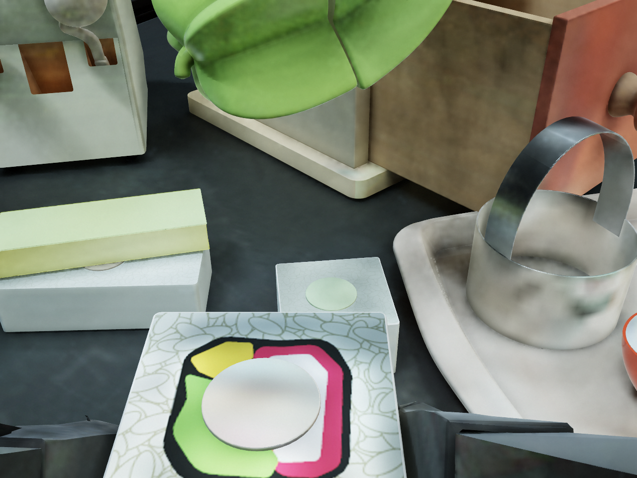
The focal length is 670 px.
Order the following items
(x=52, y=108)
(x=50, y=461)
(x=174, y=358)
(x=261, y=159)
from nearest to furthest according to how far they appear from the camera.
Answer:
1. (x=50, y=461)
2. (x=174, y=358)
3. (x=52, y=108)
4. (x=261, y=159)

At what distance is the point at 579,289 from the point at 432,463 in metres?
0.157

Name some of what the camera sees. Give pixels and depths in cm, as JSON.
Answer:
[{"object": "toy spoon", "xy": [66, 16], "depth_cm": 27.9}, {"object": "metal ring", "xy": [545, 307], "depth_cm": 22.3}]

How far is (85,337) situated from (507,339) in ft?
0.497

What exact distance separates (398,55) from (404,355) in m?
0.117

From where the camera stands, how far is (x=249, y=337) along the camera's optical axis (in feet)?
0.331

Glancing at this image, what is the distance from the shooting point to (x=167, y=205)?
254 millimetres

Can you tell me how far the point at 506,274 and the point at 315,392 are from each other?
0.490 feet

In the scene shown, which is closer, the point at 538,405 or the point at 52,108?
the point at 538,405

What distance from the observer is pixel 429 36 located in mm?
270

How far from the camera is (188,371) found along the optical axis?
0.312 feet

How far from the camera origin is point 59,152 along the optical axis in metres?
0.338

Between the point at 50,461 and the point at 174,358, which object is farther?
the point at 174,358

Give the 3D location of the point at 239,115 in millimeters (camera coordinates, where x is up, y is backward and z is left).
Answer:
(27, -147, 17)

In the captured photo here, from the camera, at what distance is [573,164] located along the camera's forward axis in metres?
0.277

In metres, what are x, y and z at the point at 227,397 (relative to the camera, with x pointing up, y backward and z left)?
(-0.021, -0.090, 0.012)

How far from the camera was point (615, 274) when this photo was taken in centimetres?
21.7

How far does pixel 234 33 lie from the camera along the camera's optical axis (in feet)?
0.442
